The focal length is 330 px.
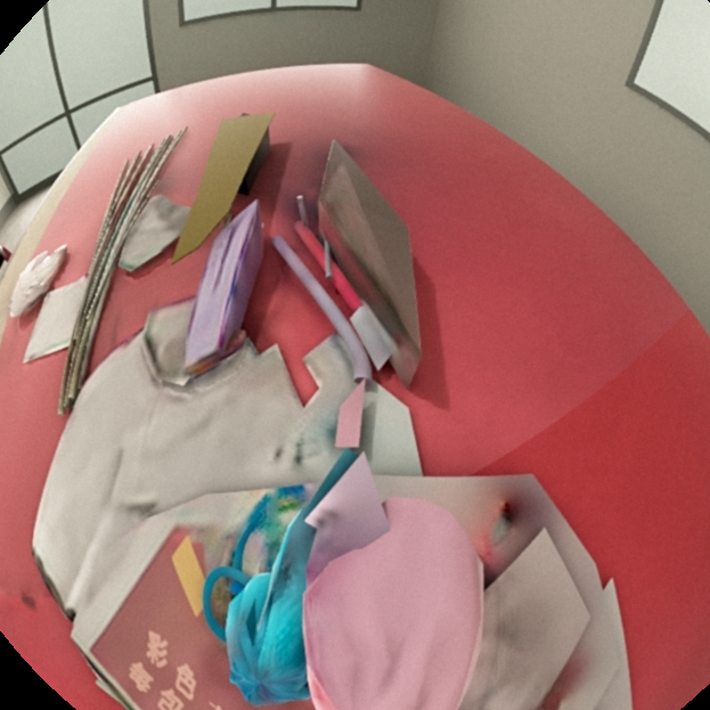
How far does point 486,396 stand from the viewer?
0.275 m

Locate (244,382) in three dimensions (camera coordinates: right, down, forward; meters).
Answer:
(-0.092, 0.023, 0.262)

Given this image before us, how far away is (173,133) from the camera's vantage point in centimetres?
58.5

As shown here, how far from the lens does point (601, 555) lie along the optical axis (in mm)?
192

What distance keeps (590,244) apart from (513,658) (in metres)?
0.563

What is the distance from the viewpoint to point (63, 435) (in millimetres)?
219

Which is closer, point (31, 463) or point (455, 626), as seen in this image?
point (455, 626)

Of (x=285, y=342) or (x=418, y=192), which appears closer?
(x=285, y=342)

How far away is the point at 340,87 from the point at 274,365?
101.7cm

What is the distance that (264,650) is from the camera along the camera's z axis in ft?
0.315

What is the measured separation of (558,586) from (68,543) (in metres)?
0.376

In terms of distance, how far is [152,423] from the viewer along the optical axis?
0.234 metres

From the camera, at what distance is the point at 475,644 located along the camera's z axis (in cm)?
9.9

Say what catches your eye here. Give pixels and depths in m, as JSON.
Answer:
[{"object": "pink oval-headed stick", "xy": [394, 555], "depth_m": 0.118}, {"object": "purple wedge", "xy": [229, 269], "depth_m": 0.282}, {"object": "flat carton", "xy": [362, 237], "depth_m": 0.287}]

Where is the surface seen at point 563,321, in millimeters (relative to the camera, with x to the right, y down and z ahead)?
(243, -37, 326)

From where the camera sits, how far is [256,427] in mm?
242

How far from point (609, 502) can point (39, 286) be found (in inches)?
27.96

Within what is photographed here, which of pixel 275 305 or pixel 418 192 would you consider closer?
pixel 275 305
